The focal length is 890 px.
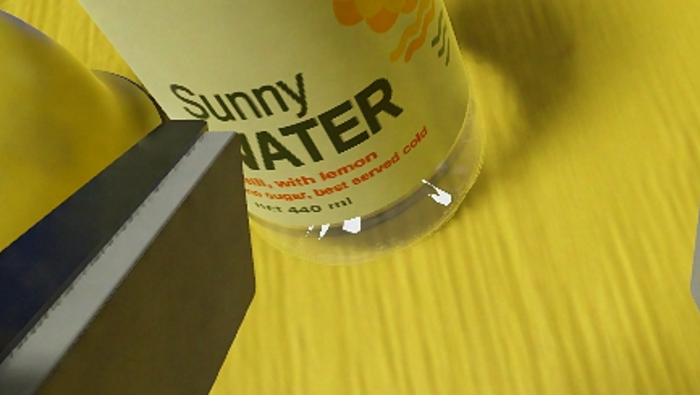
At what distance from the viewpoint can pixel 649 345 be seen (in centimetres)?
17.2

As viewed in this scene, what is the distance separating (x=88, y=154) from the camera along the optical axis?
8.66 inches

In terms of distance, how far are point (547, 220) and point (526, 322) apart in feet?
0.084

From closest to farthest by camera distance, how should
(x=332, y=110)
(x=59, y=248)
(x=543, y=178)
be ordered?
(x=59, y=248), (x=332, y=110), (x=543, y=178)

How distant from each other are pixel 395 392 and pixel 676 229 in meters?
0.069

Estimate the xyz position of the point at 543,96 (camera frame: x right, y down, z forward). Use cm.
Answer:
(4.8, -2.5, 21.7)

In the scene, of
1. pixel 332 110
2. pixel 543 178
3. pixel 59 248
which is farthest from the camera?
pixel 543 178

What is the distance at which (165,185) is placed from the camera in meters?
0.073

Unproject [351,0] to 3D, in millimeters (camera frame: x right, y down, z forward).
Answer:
(0, -33, 152)

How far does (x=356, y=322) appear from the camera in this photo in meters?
0.198

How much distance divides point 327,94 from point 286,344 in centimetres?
6.5

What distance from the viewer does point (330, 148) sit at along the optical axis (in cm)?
17.2

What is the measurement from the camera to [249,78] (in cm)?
15.6

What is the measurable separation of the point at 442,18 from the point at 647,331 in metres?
0.075

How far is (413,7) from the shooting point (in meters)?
0.165

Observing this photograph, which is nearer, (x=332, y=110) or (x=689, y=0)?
(x=332, y=110)

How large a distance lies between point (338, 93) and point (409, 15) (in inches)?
0.77

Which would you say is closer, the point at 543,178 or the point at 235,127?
the point at 235,127

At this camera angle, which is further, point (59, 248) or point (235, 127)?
point (235, 127)

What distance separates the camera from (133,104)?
0.818ft

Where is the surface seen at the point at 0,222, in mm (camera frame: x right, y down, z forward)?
(-77, 6, 207)

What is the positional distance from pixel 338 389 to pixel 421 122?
0.059m

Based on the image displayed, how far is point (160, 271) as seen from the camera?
0.065 m
